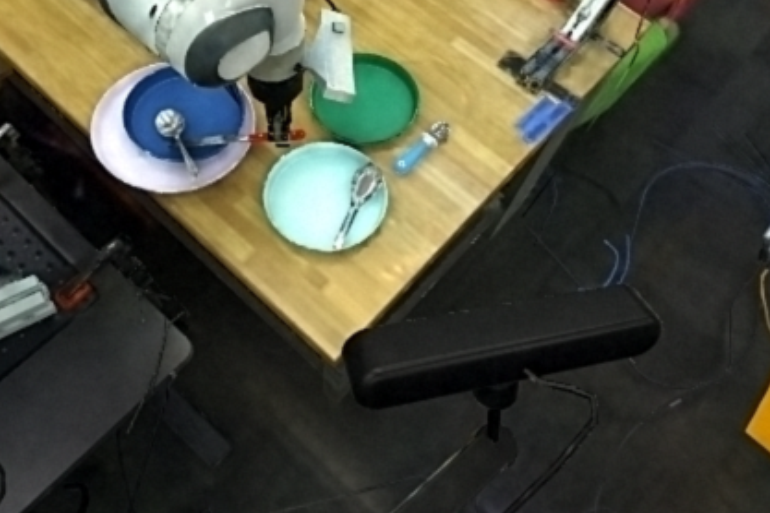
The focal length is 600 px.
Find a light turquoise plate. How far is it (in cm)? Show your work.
Pixel: (303, 194)
Edges: (267, 176), (348, 205)
Apparent size = √((348 - 267)² + (205 - 176)²) = 86 px
Physical size ≈ 13.0 cm
Distance = focal length × physical size / apparent size = 600 × 13.0 / 86 = 90.7 cm
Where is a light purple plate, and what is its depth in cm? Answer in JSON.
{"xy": [163, 179], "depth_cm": 90.4}
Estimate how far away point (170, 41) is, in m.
0.59
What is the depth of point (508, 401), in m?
0.34
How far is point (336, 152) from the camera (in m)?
0.95
